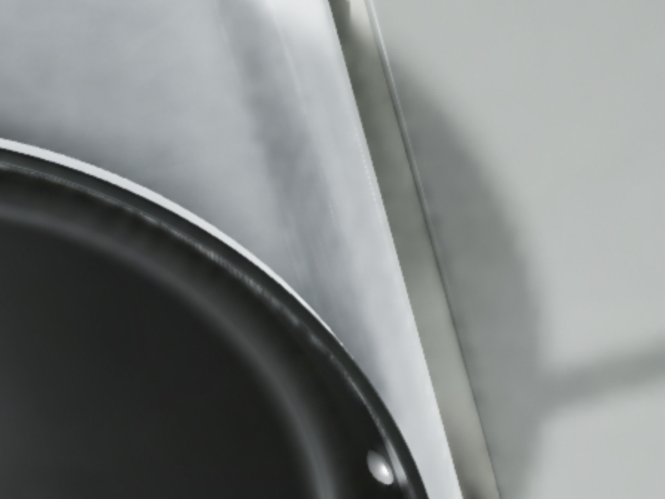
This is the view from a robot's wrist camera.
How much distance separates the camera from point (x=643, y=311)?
28.1 cm
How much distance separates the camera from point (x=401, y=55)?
24.3 cm
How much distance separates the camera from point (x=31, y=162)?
17.5 cm
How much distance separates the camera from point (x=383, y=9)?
23.9 cm
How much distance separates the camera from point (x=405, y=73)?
24.5 cm
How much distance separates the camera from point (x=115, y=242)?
22.9 cm
